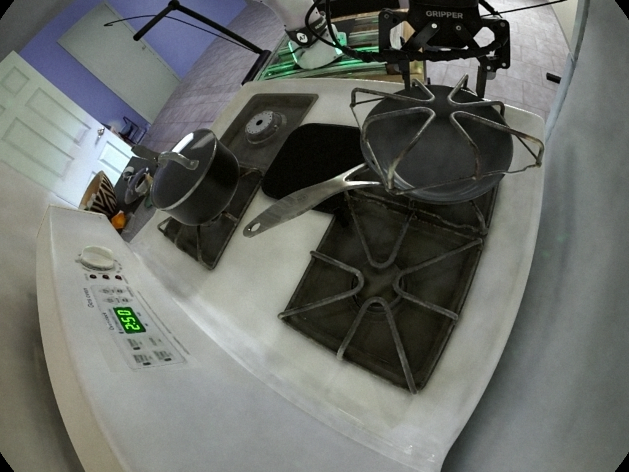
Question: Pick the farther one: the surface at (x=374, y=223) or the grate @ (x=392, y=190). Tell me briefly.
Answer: The surface at (x=374, y=223) is more distant.

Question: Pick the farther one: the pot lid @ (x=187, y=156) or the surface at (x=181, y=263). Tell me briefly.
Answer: The surface at (x=181, y=263) is more distant.

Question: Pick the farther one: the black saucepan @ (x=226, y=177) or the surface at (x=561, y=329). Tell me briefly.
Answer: The black saucepan @ (x=226, y=177) is more distant.

